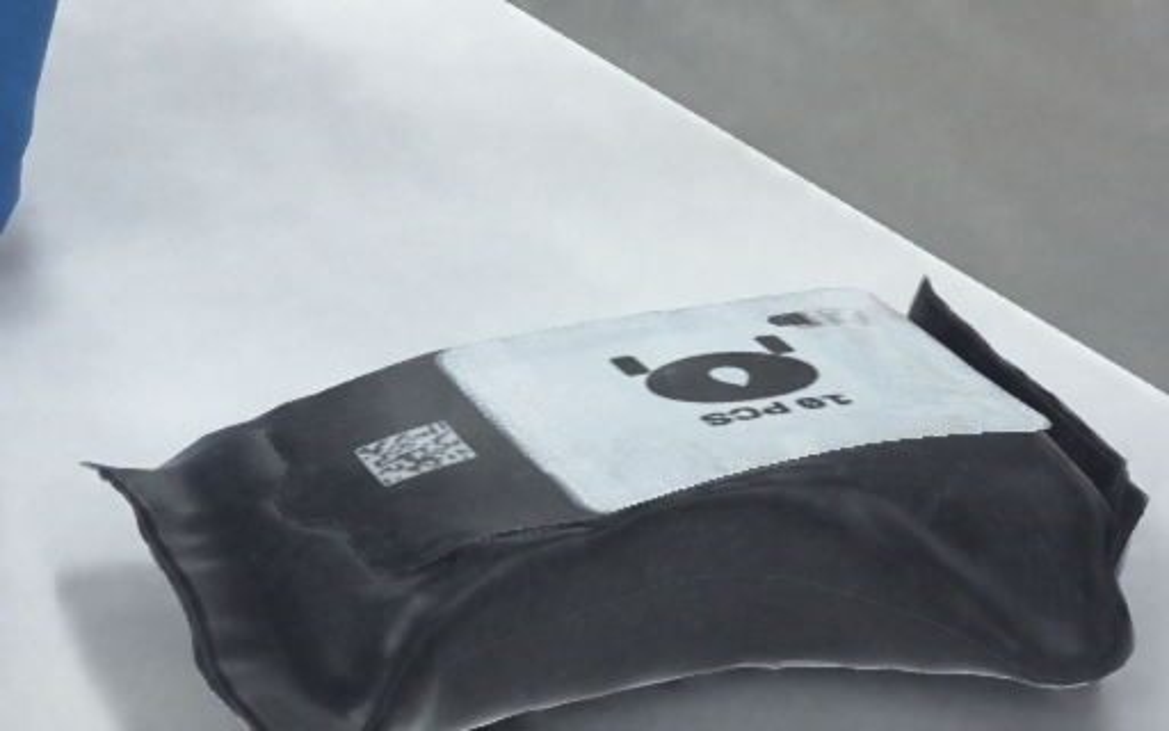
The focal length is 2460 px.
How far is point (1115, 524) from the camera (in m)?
0.297
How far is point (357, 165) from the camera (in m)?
0.529
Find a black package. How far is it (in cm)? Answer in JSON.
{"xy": [423, 496], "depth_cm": 28.7}
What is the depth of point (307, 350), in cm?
41.3
